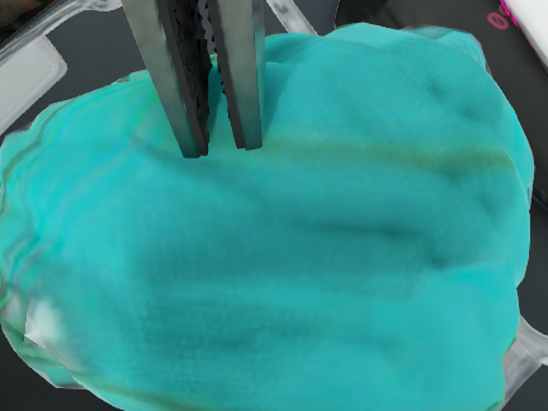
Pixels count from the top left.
- What's the straight distance from the spot at pixel (32, 296) over to the turquoise folded garment at pixel (402, 165) (m)?
- 0.105 m
- Checking: how far is the spot at pixel (226, 122) from my camera right now (m)?
- 0.133 m
- What is the direct line distance between the spot at pixel (225, 122) and the spot at pixel (330, 128) (m)?
- 0.026 m
- Tell me the distance from the viewpoint to the turquoise folded garment at pixel (402, 165). Measure in m.
- 0.130 m
